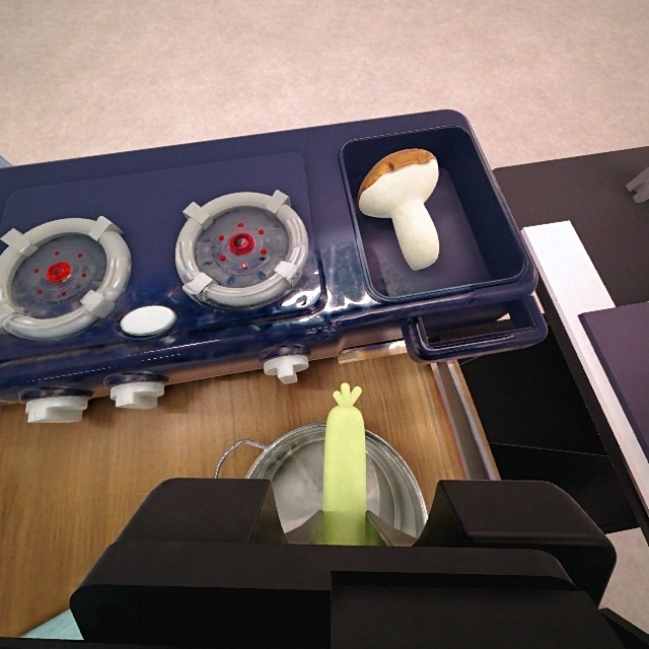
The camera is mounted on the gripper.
Seen from the gripper's frame, the fingertips reach the toy mushroom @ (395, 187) by moving 3.4 cm right, 16.0 cm up and 10.4 cm forward.
